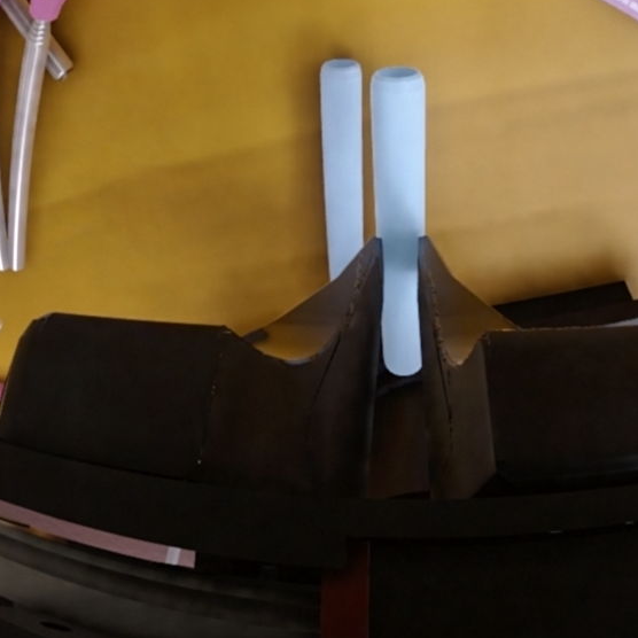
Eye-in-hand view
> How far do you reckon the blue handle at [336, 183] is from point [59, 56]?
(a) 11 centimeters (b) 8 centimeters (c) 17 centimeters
(a) 11 centimeters
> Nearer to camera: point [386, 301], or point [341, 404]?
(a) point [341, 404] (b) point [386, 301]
(a) point [341, 404]
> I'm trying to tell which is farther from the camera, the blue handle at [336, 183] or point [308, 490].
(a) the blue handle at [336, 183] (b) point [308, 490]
(a) the blue handle at [336, 183]
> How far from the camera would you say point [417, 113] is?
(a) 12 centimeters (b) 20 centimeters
(a) 12 centimeters
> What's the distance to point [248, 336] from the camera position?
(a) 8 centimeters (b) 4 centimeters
(a) 8 centimeters
